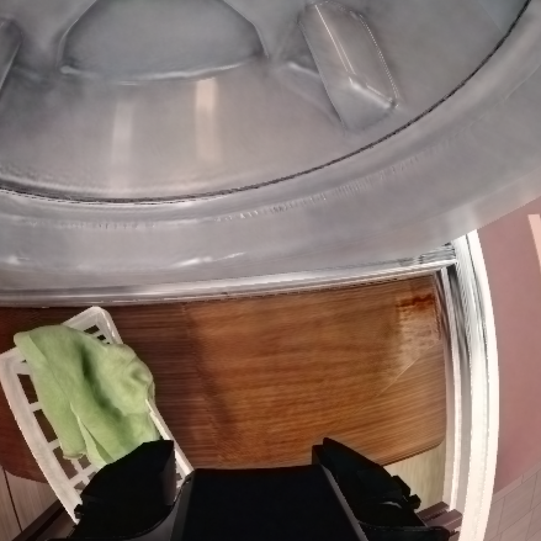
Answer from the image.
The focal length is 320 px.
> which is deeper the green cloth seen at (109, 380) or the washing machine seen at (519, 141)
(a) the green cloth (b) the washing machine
(a) the green cloth
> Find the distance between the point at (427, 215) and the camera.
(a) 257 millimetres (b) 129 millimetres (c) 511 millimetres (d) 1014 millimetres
(b) 129 millimetres
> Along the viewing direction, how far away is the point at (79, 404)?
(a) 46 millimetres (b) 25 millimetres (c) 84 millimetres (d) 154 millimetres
(d) 154 millimetres
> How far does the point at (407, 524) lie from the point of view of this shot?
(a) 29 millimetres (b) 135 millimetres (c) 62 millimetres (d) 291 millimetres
(c) 62 millimetres
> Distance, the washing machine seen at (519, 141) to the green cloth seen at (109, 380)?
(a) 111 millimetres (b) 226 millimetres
(b) 226 millimetres
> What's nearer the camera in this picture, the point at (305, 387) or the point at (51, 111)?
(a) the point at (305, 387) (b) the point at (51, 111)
(b) the point at (51, 111)
